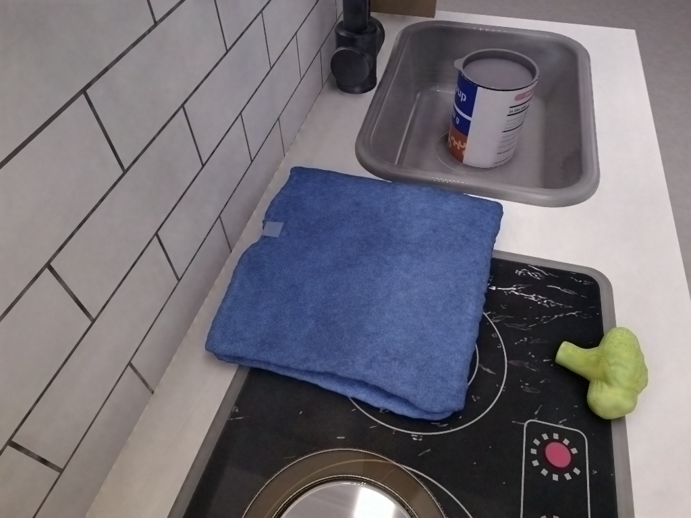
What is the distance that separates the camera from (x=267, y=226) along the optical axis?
30.1cm

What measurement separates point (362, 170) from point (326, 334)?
0.494ft

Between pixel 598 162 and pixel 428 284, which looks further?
pixel 598 162

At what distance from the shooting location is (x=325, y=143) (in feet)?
1.240

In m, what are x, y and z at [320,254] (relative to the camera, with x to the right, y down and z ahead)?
(-0.015, -0.003, 0.283)

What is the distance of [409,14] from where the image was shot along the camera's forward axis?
20.08 inches

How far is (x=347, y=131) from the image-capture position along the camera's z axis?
387 millimetres

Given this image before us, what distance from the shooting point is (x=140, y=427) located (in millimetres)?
239

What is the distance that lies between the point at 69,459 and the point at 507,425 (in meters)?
0.194

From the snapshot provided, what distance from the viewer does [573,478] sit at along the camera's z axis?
215 millimetres

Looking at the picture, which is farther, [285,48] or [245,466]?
[285,48]

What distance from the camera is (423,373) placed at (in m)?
0.232

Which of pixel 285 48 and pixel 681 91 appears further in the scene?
pixel 681 91

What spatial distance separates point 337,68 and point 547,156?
0.203 m

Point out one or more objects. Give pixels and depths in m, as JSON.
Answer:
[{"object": "blue folded towel", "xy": [389, 280], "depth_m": 0.268}, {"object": "green vegetable", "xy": [611, 370], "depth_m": 0.223}, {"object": "faucet", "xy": [356, 17], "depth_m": 0.375}]

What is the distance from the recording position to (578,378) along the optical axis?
24.5 centimetres

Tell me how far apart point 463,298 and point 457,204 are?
0.242ft

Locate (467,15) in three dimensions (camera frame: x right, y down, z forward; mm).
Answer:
(130, -258, 508)
